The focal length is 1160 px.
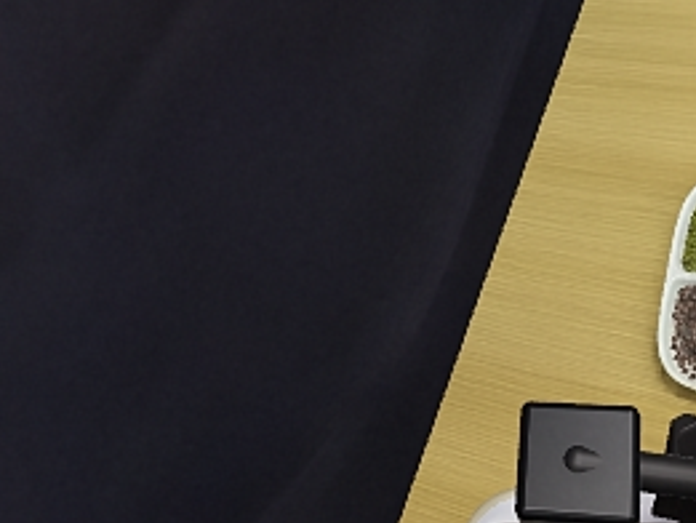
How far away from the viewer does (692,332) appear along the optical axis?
0.742m

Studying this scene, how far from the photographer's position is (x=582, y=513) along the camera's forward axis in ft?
1.285

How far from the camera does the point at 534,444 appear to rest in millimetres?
405

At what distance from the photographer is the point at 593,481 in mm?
395

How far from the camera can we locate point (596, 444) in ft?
1.313

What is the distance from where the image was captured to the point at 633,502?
390 mm
